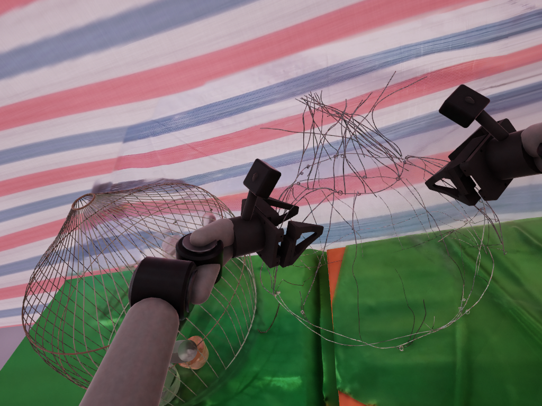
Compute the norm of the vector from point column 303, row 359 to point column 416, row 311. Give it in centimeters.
24.9 cm
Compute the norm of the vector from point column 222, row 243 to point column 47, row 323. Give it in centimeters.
101.6 cm
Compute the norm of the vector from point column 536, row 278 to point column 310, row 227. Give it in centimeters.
44.2 cm
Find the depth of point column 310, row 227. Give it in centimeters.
46.7 cm
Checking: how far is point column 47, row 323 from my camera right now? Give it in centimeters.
106.4 cm
